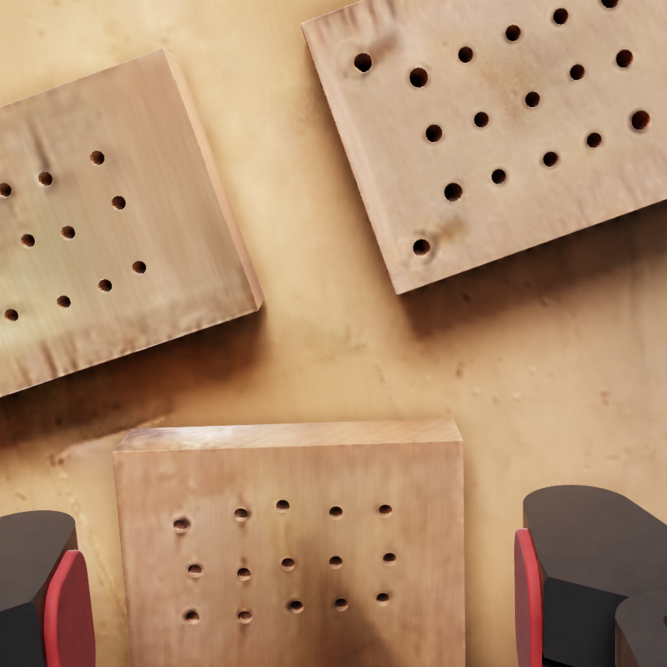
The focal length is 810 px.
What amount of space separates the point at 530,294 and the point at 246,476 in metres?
0.090

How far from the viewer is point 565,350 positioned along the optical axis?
0.725ft

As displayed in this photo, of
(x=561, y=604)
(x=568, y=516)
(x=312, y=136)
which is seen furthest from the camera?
(x=312, y=136)

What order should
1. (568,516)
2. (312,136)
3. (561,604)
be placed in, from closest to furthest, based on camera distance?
(561,604) < (568,516) < (312,136)

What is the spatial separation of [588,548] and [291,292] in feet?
0.327

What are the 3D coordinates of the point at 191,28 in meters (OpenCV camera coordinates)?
(-0.036, -0.078, 0.206)

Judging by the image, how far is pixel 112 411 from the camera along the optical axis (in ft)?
0.743

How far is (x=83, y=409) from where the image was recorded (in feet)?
0.743

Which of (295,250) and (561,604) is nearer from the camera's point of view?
(561,604)

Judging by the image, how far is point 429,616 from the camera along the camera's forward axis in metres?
0.216

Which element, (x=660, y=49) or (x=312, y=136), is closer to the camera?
(x=660, y=49)

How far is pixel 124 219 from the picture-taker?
0.645 ft

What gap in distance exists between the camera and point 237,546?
0.213 metres

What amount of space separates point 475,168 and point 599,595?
0.326ft

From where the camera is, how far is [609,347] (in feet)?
0.724

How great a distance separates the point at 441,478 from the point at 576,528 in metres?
0.042

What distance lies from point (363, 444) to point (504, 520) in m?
0.054

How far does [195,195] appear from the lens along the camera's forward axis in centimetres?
19.5

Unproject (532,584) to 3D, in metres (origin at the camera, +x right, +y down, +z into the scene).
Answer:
(0.040, 0.050, 0.161)

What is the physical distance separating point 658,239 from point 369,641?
0.434 ft

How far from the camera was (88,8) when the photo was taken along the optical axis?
0.674 ft

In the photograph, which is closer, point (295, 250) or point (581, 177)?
point (581, 177)

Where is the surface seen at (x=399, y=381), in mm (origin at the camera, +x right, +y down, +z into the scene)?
(18, 13, 223)
